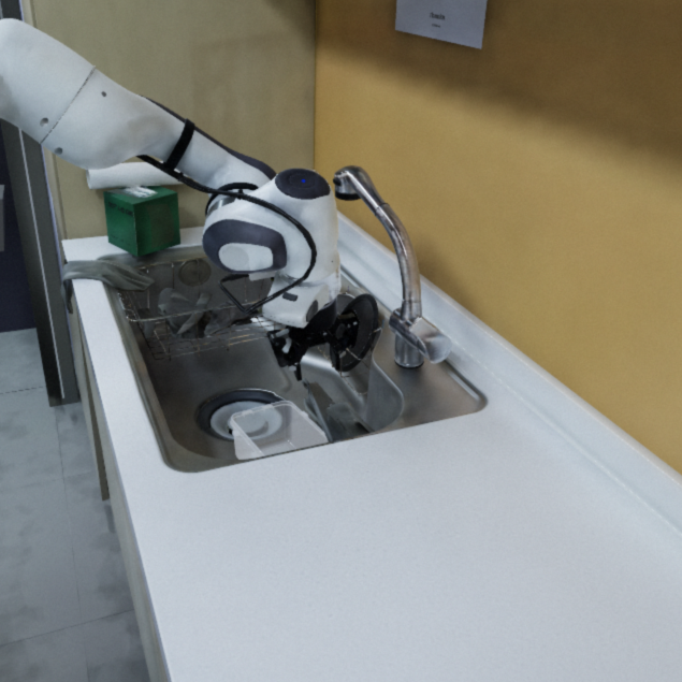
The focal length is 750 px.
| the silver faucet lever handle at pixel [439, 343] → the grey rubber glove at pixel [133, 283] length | 2.4ft |
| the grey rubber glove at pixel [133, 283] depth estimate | 5.1ft |
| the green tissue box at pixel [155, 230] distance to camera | 5.4ft |
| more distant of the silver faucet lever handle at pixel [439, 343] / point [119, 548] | point [119, 548] |
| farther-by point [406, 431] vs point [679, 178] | 0.8ft |
